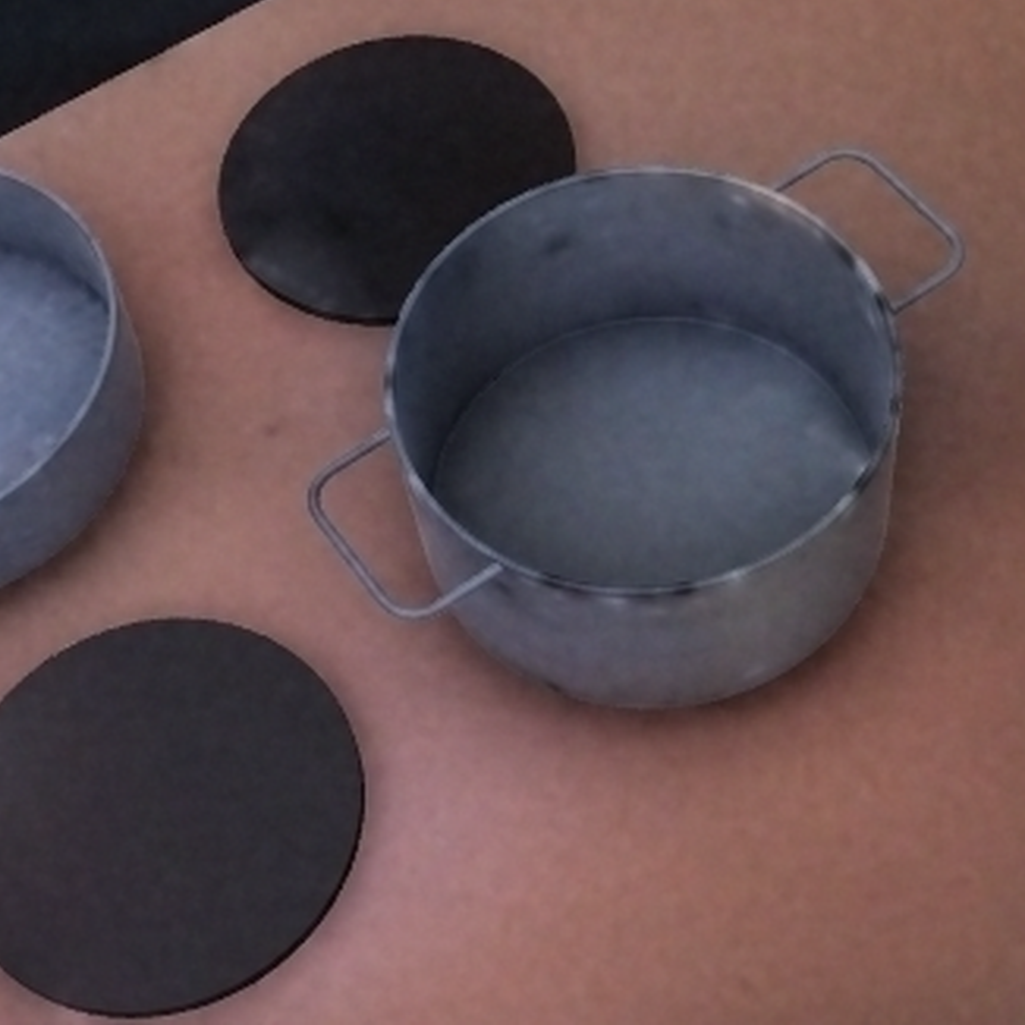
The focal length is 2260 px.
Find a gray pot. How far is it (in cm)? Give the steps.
Pixel: (548, 429)
Opposite edges: (521, 675), (757, 183)
Apparent size = √((757 − 521)² + (675 − 183)²) = 546 px
Actual size ≈ 12.8 cm
Distance from the camera = focal length × actual size / apparent size = 2260 × 12.8 / 546 = 53.0 cm
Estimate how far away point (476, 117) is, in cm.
62.9
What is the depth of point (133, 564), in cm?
57.0
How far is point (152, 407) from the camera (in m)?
0.595
